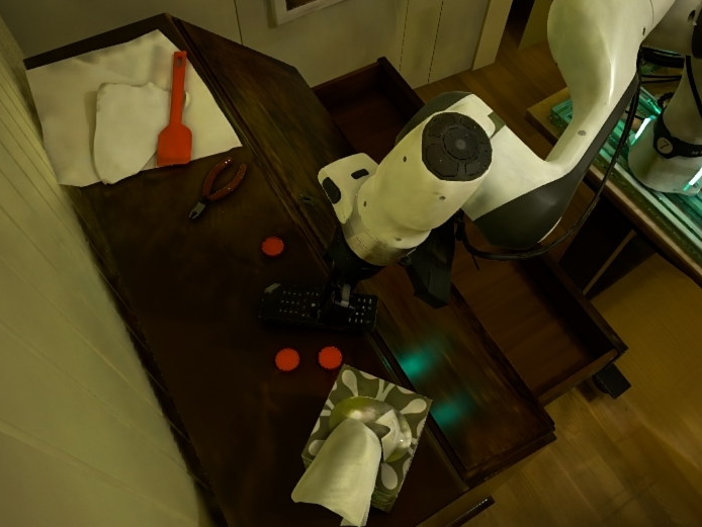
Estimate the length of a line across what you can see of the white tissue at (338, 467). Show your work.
True size ≈ 6.7 cm
Endpoints: (316, 456), (374, 486)
Apparent size = √((374 − 316)² + (486 − 456)²) = 65 px
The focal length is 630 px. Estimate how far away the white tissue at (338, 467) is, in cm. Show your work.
Depth = focal length × true size / apparent size = 630 × 6.7 / 65 = 64.9 cm
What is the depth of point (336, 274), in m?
0.76
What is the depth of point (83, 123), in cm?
105.2
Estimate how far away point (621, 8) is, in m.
0.68
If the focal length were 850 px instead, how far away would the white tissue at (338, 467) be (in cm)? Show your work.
Depth = focal length × true size / apparent size = 850 × 6.7 / 65 = 87.6 cm
